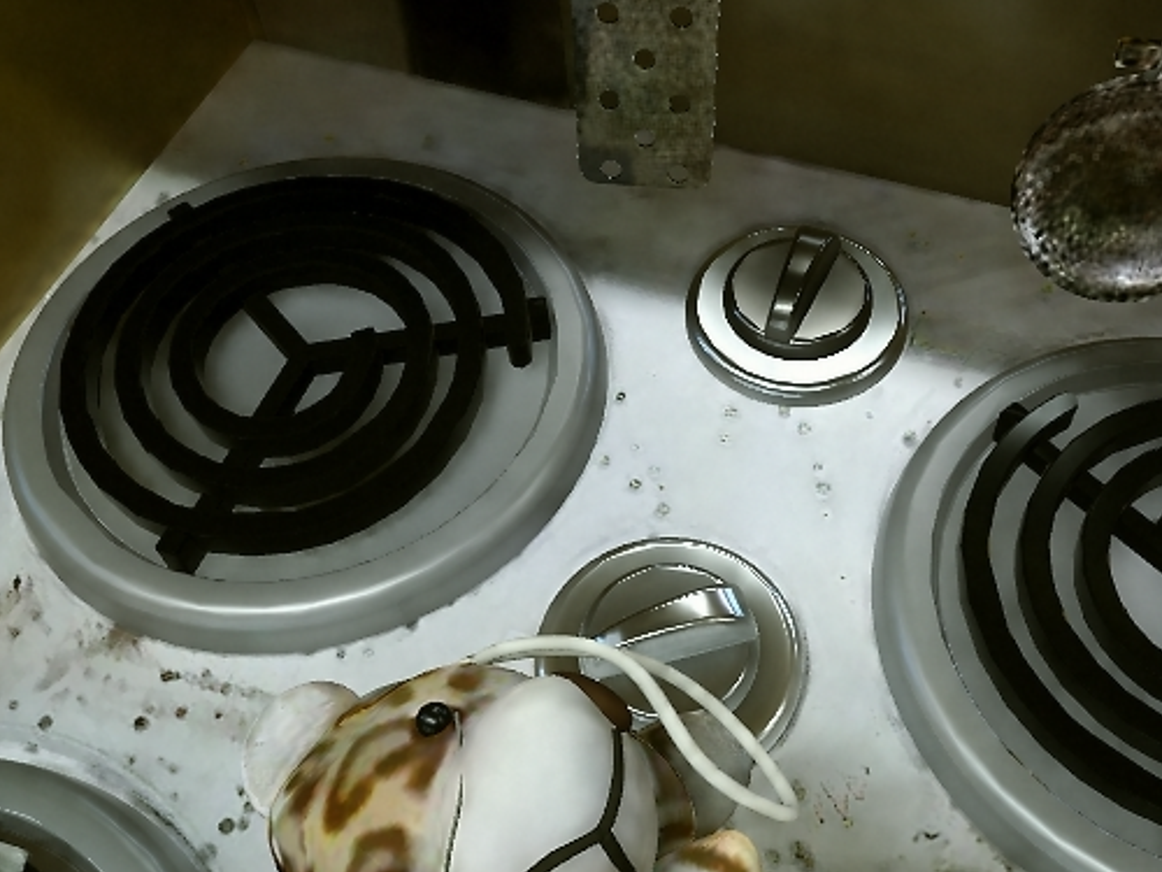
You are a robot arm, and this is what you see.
### will need to grip the stove knob near (x=802, y=312), how wide is it
(in inches)
approximately 1.4 inches

